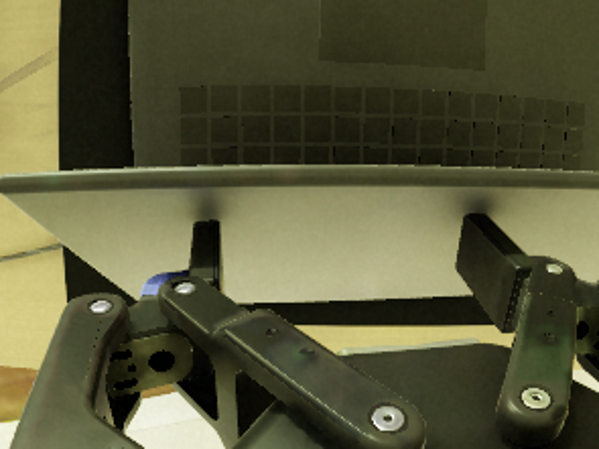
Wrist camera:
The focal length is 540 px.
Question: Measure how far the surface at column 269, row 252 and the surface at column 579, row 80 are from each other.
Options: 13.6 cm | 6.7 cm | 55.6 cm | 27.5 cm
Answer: 27.5 cm

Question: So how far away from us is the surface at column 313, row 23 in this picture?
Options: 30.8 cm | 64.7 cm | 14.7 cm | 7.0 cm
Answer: 30.8 cm

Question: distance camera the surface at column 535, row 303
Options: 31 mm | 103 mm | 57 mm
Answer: 103 mm

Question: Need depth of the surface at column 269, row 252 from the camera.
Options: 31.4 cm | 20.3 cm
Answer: 20.3 cm

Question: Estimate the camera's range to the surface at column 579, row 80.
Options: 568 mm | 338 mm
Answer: 338 mm

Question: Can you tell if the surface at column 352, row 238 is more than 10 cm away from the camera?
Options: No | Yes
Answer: Yes

